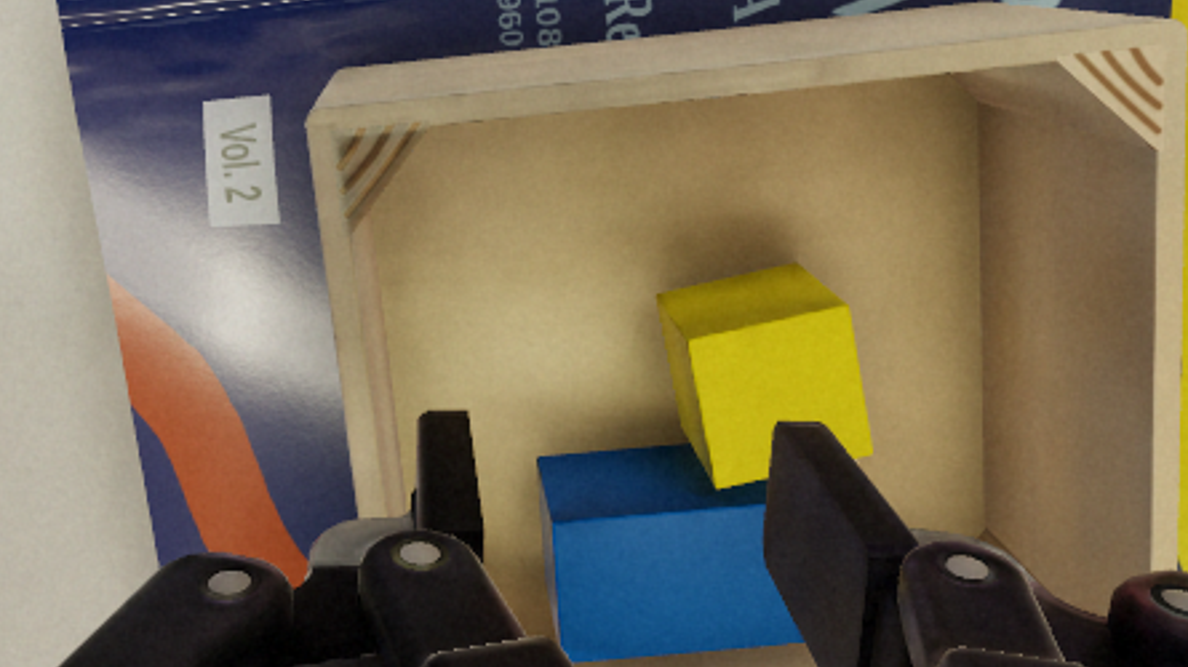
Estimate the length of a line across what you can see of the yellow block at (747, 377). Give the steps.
Real size: about 3.7 cm
Opposite edges: (675, 394), (856, 353)
Size in pixels = sqrt((856 - 675)^2 + (394 - 353)^2) = 186 px
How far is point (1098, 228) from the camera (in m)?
0.199
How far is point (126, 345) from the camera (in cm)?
24.7
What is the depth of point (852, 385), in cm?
21.7
